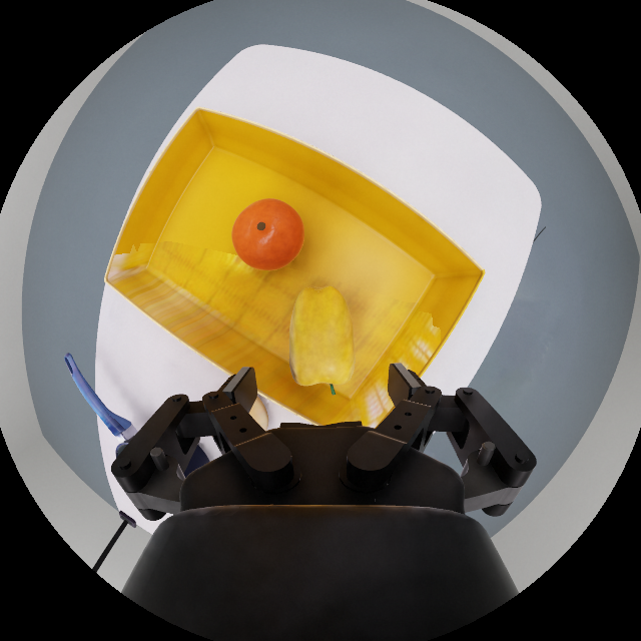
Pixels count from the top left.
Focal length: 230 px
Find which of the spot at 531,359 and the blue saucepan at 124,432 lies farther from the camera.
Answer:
the spot at 531,359
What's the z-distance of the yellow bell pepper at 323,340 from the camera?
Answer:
about 21.0 cm
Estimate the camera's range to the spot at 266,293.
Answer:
about 26.7 cm
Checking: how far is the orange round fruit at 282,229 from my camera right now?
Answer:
about 19.1 cm
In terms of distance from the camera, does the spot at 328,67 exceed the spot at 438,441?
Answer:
nope
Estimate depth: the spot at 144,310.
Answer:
about 22.1 cm
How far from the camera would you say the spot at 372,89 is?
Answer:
about 21.1 cm
